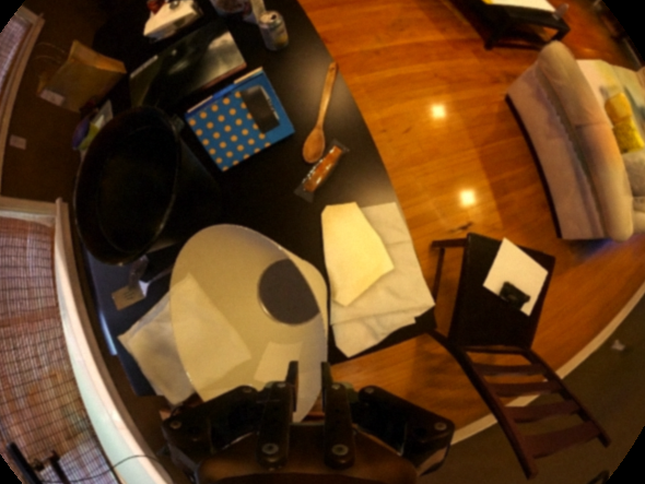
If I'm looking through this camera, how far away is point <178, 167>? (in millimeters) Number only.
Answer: 316
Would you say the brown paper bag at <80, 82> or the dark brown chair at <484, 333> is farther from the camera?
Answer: dark brown chair
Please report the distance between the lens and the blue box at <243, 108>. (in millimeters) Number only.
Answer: 488
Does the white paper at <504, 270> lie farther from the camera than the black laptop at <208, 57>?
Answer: Yep.
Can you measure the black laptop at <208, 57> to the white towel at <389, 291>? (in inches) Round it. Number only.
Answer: 32
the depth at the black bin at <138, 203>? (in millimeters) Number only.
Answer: 498
